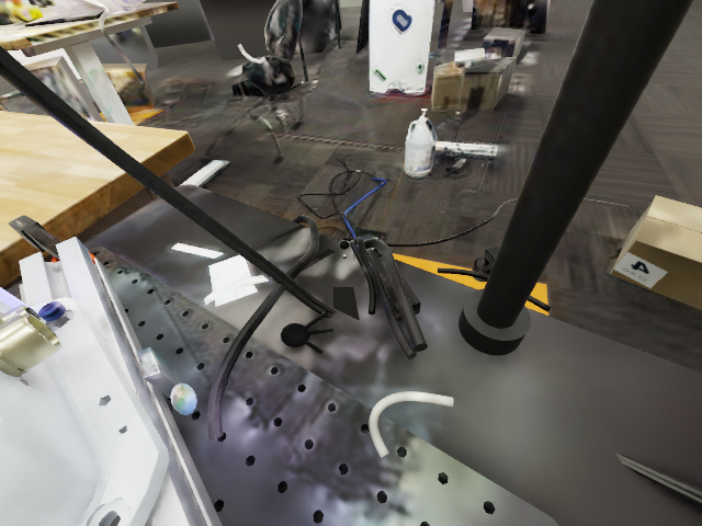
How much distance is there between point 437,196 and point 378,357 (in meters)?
1.526

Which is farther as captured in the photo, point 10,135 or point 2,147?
point 10,135

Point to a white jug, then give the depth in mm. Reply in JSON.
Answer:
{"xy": [422, 145], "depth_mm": 1676}

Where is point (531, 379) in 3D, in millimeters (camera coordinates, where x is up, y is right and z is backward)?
(-83, 129, -225)

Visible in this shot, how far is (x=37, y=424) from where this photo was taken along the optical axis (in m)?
0.126

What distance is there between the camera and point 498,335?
0.226 meters

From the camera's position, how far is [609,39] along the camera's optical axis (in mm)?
107

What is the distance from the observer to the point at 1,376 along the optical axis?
0.130 meters

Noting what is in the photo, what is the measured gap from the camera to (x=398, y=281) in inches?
10.21

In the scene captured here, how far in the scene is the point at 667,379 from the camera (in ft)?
0.716

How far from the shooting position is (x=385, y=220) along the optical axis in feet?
5.045

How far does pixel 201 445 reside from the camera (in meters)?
0.198

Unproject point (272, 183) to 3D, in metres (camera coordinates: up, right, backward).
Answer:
(0.466, -0.460, -1.845)

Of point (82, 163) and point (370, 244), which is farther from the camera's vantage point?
point (82, 163)

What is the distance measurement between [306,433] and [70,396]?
0.129m

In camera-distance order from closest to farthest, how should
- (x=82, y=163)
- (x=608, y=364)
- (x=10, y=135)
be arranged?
1. (x=608, y=364)
2. (x=82, y=163)
3. (x=10, y=135)

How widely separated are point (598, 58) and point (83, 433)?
0.878 feet

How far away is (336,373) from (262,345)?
61 mm
